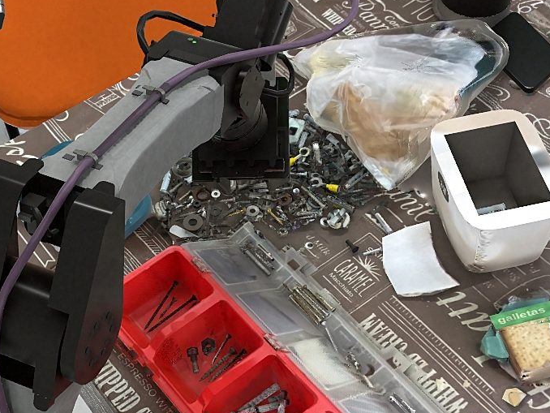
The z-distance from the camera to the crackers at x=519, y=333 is 41.3 in.
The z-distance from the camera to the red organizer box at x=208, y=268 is 42.6 in.
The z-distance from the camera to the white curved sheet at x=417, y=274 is 44.1 in.
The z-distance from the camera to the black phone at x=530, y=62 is 50.7 in.
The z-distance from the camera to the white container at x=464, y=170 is 46.0 in.
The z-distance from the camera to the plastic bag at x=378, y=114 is 45.6 in.
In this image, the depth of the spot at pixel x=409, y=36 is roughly 49.3 in.
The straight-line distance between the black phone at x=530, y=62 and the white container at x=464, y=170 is 8.1 in.
